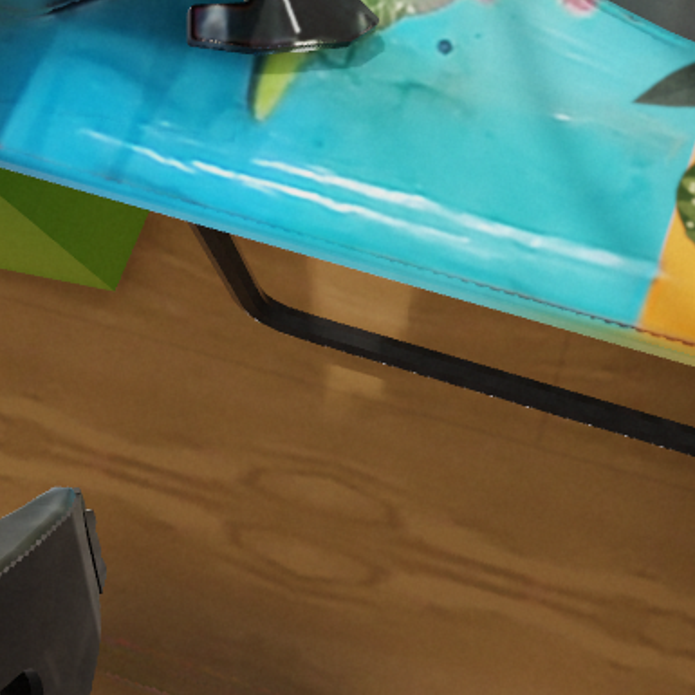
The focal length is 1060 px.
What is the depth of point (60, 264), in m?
0.574
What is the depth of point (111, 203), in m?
0.572
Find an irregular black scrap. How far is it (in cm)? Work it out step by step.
Pixel: (342, 20)
Edges: (187, 20), (378, 20)
Span in the image = 378 - 187 = 191 px
True span ≈ 5.5 cm
Distance from the camera = focal length · true span / span in the image = 1060 · 5.5 / 191 = 30.5 cm
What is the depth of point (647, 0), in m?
0.295
